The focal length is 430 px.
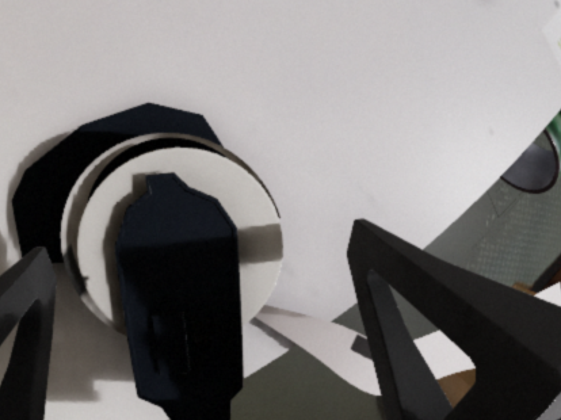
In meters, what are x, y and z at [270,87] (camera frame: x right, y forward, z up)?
(-0.003, 0.152, 0.044)

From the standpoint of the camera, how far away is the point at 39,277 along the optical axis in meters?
0.099

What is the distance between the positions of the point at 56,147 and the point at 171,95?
0.045 meters

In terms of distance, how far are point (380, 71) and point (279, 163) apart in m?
0.055

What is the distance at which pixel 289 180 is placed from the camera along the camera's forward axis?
15.7 centimetres

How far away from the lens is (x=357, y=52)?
0.158 m

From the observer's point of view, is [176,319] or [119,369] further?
[119,369]

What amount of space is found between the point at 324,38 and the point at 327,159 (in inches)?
1.80

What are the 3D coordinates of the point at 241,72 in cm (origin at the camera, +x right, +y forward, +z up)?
(-1.3, 14.9, 4.9)

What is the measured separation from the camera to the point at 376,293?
113 millimetres

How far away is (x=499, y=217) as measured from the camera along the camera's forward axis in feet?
4.223

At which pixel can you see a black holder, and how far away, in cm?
(149, 248), 11.0 cm

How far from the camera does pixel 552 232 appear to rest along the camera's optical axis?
1.362 meters

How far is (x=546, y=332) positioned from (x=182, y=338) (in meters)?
0.088

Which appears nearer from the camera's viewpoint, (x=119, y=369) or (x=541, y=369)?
(x=541, y=369)

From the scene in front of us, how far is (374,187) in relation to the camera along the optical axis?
0.166 metres

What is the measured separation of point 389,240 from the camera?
0.103 m

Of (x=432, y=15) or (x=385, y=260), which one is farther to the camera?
(x=432, y=15)
